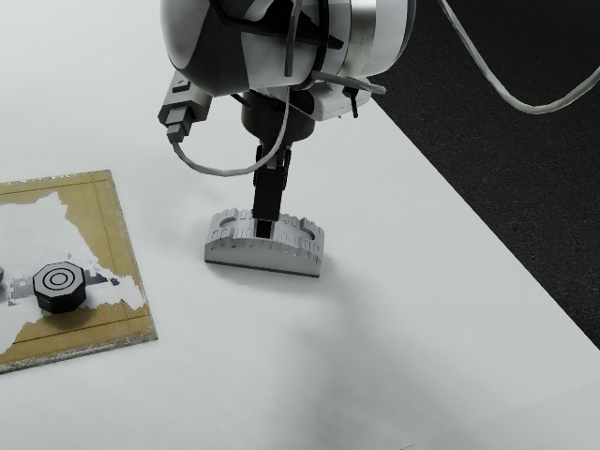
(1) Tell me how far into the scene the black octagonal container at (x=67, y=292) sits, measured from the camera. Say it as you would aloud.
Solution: Six hundred thirteen millimetres.
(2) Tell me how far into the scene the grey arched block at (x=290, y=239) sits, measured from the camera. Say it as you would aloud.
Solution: Six hundred ninety-one millimetres.
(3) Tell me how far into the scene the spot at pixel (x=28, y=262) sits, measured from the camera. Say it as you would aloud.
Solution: Six hundred seventy-two millimetres.
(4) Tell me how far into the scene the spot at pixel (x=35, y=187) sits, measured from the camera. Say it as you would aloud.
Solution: Seven hundred sixty-eight millimetres.
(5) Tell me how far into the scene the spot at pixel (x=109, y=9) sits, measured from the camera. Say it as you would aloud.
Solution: One thousand two hundred one millimetres.
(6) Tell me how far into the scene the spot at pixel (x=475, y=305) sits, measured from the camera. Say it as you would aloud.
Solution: Seven hundred eighteen millimetres.
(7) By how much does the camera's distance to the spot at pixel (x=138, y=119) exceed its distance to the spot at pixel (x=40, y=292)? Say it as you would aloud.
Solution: Three hundred thirteen millimetres.
